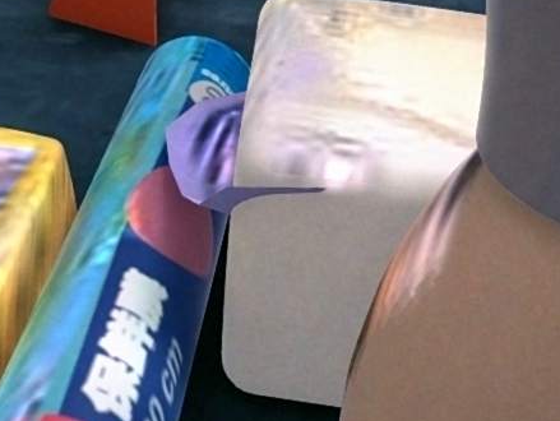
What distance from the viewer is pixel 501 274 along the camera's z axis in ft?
0.443

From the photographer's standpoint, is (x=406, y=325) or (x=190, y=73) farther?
(x=190, y=73)

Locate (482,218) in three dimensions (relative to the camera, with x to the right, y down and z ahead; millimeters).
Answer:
(32, 1, 138)

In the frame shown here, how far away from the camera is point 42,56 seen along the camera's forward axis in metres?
0.397

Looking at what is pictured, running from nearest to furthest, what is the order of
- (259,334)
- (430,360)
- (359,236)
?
(430,360)
(359,236)
(259,334)

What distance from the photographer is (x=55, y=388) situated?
0.191 meters

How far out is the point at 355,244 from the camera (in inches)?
8.12

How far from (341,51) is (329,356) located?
0.084 metres

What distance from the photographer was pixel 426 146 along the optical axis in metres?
0.205

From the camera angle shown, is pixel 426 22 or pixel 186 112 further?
pixel 186 112

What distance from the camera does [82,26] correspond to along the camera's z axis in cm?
42.3

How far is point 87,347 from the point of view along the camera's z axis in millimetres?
201

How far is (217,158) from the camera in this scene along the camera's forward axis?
254mm

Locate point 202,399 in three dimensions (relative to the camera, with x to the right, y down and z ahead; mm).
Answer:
(-23, 56, 250)

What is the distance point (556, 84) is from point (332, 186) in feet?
0.287

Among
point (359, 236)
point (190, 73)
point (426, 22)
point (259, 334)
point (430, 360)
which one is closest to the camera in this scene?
point (430, 360)

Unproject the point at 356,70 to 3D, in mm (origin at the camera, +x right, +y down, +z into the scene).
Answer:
(20, -37, 230)

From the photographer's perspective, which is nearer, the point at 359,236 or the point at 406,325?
the point at 406,325

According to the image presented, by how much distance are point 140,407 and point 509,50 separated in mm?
121

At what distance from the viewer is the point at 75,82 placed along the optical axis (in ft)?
1.253

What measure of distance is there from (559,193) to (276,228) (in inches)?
3.62

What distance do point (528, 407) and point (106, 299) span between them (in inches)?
4.45

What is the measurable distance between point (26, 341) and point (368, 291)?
8.7cm
